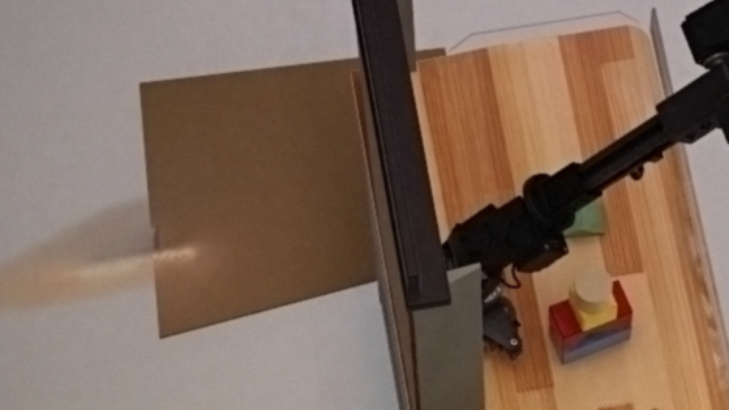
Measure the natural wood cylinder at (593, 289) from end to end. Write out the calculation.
True size ≈ 3.8 cm
Edges: (593, 266), (593, 314)
Apparent size = 314 - 266 = 48 px
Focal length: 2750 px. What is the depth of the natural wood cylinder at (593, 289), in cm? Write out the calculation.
Distance from the camera = focal length * true size / apparent size = 2750 * 3.8 / 48 = 217.7 cm
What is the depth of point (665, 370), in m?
2.19
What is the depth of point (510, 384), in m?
2.18
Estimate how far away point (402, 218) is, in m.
1.81
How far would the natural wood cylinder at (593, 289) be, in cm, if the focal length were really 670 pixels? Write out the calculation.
Distance from the camera = focal length * true size / apparent size = 670 * 3.8 / 48 = 53.0 cm
